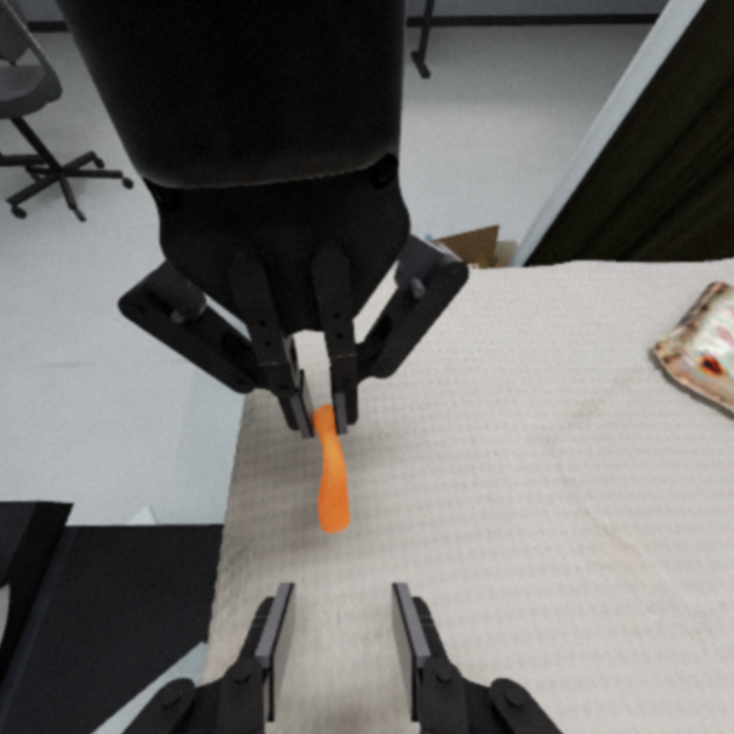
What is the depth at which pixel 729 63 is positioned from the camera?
0.527 metres

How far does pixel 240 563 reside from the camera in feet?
0.568

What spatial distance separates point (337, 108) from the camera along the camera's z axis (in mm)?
56

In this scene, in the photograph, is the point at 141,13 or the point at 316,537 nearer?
the point at 141,13

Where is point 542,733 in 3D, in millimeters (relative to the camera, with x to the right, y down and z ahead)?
(45, 96, 70)

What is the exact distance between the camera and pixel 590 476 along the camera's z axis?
0.228 m

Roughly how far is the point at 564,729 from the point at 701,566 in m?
0.145

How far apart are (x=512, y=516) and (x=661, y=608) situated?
9.8 centimetres

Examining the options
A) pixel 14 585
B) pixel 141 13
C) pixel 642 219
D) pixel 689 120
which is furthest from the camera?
pixel 642 219

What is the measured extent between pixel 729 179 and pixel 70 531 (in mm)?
997

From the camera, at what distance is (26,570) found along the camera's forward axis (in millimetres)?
148

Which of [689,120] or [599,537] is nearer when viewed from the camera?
[599,537]

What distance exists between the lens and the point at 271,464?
208 mm

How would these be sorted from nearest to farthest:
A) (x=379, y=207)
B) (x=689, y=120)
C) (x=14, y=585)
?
(x=379, y=207) → (x=14, y=585) → (x=689, y=120)

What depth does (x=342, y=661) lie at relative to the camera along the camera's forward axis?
15.4 centimetres

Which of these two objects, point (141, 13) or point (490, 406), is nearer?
point (141, 13)

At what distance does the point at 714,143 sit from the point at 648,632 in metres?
0.783

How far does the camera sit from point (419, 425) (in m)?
0.237

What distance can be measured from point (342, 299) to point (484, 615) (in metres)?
0.217

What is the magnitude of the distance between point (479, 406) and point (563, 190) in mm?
849

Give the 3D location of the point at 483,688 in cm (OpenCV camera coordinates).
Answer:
(3.6, 10.2, 8.4)

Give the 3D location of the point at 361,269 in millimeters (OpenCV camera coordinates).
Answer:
(-3, -33, 99)

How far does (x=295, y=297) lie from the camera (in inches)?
3.97
